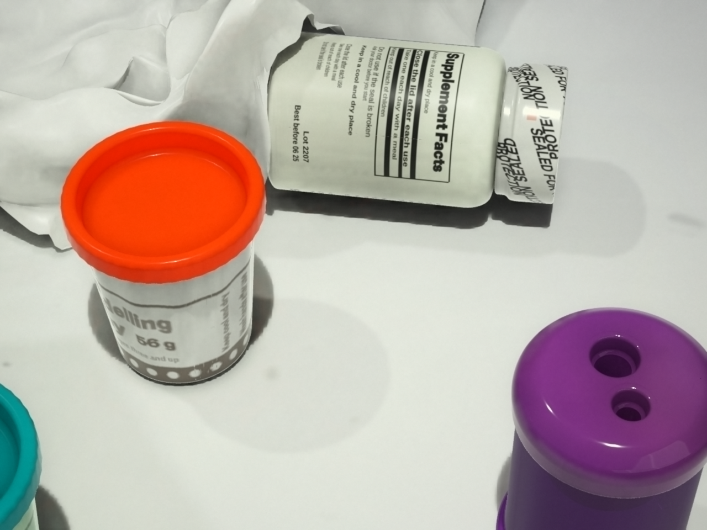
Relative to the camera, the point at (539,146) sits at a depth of 407 mm.
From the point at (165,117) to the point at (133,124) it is 16 mm.
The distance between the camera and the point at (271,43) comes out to 406 mm.
